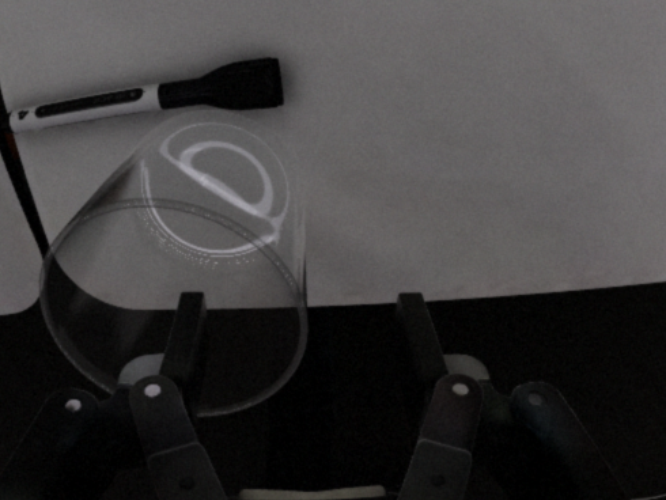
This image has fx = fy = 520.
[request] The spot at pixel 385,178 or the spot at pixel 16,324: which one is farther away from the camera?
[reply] spot at pixel 16,324
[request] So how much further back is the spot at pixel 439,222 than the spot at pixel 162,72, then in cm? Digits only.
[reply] 4.1
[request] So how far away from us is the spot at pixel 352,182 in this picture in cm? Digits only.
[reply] 21.9
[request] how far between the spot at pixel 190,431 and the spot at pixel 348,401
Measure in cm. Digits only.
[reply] 114.7
